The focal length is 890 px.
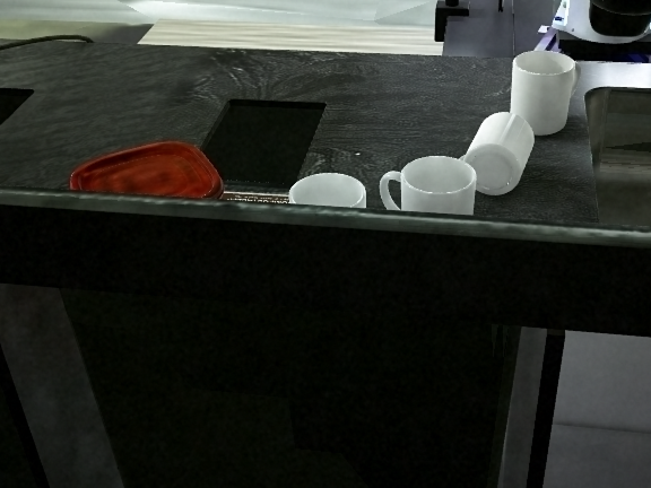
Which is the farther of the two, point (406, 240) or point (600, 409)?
point (600, 409)

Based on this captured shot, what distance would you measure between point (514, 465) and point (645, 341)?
47.2cm

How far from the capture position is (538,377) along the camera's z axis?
93.7 centimetres

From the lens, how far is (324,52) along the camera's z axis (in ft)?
4.652

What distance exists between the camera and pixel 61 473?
3.946ft

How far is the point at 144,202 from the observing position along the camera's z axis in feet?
2.891

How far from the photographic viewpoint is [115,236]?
88.7 centimetres

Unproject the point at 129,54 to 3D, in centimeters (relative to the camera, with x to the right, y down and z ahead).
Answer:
(-31.7, -30.6, 144.2)

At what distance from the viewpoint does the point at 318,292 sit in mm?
881

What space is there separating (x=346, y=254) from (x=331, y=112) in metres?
0.444

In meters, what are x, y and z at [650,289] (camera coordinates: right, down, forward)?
(0.297, 0.042, 0.807)

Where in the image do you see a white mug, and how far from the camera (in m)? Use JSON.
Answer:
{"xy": [497, 150], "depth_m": 1.013}

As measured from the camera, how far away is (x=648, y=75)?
130.3cm

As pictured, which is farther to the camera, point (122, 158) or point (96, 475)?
point (96, 475)

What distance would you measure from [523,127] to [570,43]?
21.84 inches

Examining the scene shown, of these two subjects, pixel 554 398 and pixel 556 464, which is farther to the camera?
pixel 556 464

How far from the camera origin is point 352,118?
1.230 metres

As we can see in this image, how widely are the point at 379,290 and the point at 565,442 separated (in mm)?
999
